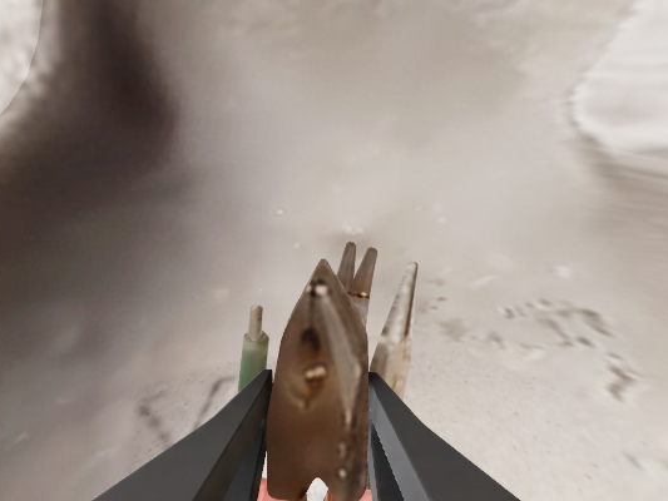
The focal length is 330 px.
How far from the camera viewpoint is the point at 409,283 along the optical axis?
121 mm

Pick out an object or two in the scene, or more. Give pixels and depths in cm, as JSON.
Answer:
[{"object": "red handled pliers", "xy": [332, 449], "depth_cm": 9.9}]

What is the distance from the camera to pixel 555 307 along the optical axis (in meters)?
0.108

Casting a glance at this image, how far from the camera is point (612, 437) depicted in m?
0.112

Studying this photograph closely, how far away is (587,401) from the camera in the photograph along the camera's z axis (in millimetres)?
114

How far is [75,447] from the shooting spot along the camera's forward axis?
4.51 inches

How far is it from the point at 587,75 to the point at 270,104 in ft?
0.227

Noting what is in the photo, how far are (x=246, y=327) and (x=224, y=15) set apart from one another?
4.37 inches

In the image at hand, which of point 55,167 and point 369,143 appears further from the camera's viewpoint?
point 369,143

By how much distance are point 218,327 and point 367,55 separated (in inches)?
4.41

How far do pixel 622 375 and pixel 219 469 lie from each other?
11.8cm

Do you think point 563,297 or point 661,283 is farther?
point 563,297

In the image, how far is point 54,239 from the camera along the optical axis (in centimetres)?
8.0

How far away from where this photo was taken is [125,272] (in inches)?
4.02

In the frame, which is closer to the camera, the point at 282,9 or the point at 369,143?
the point at 282,9

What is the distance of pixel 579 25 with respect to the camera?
0.065 m

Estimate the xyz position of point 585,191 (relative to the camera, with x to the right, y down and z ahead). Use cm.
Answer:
(5.9, -1.4, 7.8)

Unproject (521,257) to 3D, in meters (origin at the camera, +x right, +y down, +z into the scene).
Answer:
(0.059, 0.002, 0.105)
